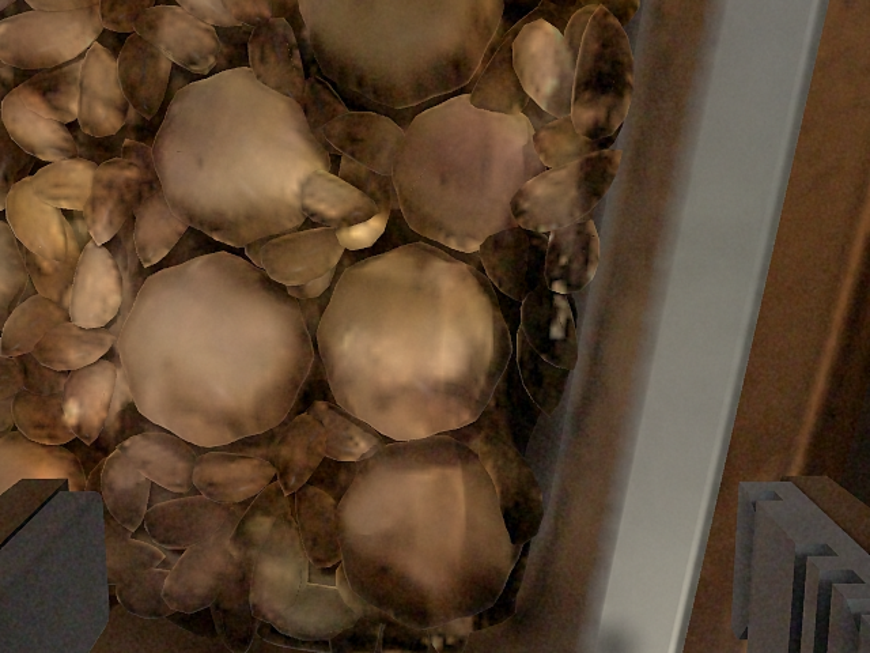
To point the jaws dead-on at the spot at pixel column 568, row 101, how much should they move horizontally and vertically in the end effector's frame?
Answer:
right: 3.1 centimeters and up: 3.9 centimeters
So if I just push forward from here, do I pass within 3 centimeters of the spot at pixel column 464, row 465?
Answer:
no
How far off is the spot at pixel column 464, row 465 from whoever took this picture?
Answer:
25.5 centimeters
How far does the TCP still need to travel forward to reach the level of the spot at pixel column 568, row 101?
Answer:
15.0 centimeters
Does the extended centerline of the gripper come within 3 centimeters of the spot at pixel column 575, row 438?
Answer:
no
